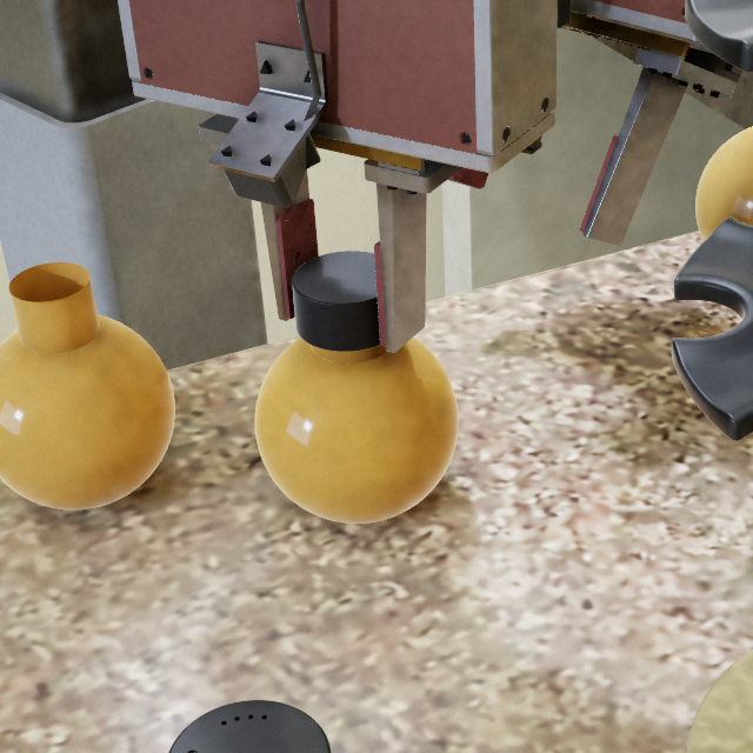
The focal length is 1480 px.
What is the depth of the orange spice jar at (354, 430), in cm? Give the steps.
True span ≈ 7.9 cm
Endpoints: (255, 431), (458, 429)
Span in pixels = √((458 − 255)² + (431 − 429)²) = 203 px
Distance = focal length × true span ÷ span in pixels = 1480 × 7.9 ÷ 203 = 57.6 cm
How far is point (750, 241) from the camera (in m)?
0.575
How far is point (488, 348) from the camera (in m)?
0.701
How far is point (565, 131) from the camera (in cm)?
171.5
